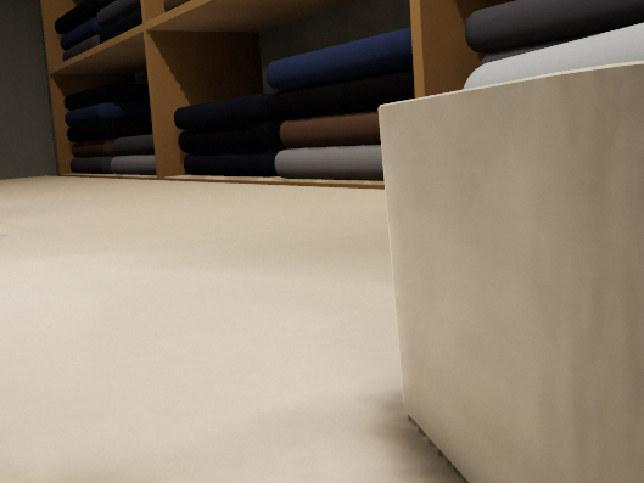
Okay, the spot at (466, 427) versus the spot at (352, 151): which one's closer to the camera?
The spot at (466, 427) sits closer.
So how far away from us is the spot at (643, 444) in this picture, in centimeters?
The depth is 11.6 cm.
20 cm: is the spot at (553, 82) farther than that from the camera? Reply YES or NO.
NO
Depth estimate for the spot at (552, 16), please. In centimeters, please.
The spot at (552, 16) sits about 87.9 cm away.
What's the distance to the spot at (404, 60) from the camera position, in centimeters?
112.2 cm or so.
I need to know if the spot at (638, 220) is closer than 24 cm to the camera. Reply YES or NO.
YES
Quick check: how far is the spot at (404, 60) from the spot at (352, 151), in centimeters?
They're about 20.1 cm apart.
